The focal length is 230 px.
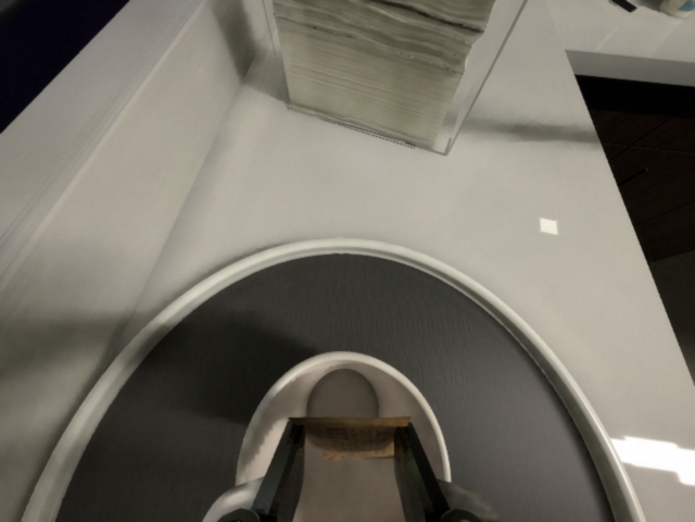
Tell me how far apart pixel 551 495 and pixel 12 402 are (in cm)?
41.1

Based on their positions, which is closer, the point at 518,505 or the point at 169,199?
the point at 518,505

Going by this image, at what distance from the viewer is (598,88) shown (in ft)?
1.779

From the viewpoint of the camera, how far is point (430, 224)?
293 mm

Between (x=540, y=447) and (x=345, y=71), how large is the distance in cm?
44.9

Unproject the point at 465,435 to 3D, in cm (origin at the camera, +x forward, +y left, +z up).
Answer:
(19.5, -10.1, -14.9)

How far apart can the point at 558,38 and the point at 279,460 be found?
2.580 ft

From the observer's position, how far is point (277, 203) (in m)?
0.299

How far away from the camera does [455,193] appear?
31.3 cm

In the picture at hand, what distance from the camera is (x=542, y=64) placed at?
0.428 m

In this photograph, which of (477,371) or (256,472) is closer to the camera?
(256,472)

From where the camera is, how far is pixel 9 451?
0.164 metres

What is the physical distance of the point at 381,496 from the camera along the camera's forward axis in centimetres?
12.6

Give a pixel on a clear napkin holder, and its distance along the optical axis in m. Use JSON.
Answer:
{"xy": [469, 36], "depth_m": 0.218}

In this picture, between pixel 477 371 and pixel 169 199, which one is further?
pixel 169 199

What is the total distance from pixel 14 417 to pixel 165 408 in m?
0.091

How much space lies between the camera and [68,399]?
197 mm

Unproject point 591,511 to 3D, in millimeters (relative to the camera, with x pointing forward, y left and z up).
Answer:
(179, -191, -196)
